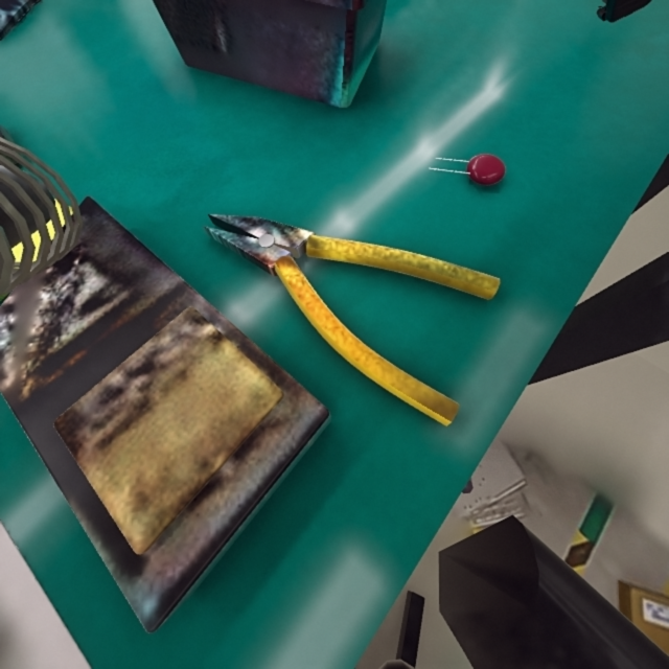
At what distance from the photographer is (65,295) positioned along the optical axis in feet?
0.360

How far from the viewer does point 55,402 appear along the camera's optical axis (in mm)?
95

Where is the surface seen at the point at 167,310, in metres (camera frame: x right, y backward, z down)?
(-0.062, -0.106, -0.009)

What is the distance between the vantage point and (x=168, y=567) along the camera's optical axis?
78 millimetres

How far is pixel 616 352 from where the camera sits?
330 mm

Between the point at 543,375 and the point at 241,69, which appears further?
the point at 543,375

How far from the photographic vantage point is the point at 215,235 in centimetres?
13.7

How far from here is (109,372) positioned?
0.098m

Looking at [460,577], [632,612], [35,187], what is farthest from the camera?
[632,612]

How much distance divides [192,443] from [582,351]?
0.452 metres

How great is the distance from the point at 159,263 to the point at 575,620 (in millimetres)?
347

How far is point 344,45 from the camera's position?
14.8 cm

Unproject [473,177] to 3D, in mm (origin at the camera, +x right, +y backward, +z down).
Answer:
(73, -150, -83)

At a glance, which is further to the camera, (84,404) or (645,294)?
(645,294)

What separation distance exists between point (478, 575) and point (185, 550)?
1.179 ft

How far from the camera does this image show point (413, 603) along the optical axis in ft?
2.275

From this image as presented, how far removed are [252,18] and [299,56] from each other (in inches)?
1.16
